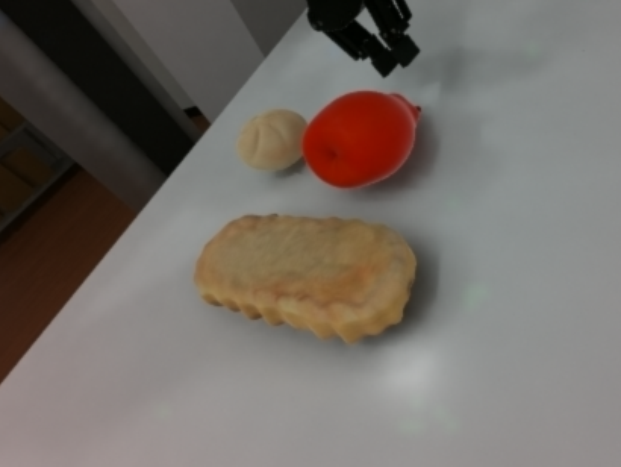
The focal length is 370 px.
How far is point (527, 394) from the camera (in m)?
0.15
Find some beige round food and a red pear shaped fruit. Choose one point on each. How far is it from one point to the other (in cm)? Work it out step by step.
Beige round food: pixel (255, 149), depth ≈ 30.6 cm
Red pear shaped fruit: pixel (364, 134), depth ≈ 22.5 cm
Offset in the image plane ≈ 8.5 cm
Depth offset = 30.6 - 22.5 = 8.1 cm
Distance = √(offset in the image plane² + depth offset²) = √(8.5² + 8.1²) = 11.7 cm
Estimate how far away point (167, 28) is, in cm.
155.8
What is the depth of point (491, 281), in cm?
18.5
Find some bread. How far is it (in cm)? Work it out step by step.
Pixel: (249, 267)
Opposite edges: (295, 328), (313, 218)
Apparent size = √((313 - 295)² + (328 - 218)²) = 111 px
Actual size ≈ 6.2 cm
Distance = focal length · actual size / apparent size = 370 · 6.2 / 111 = 20.7 cm
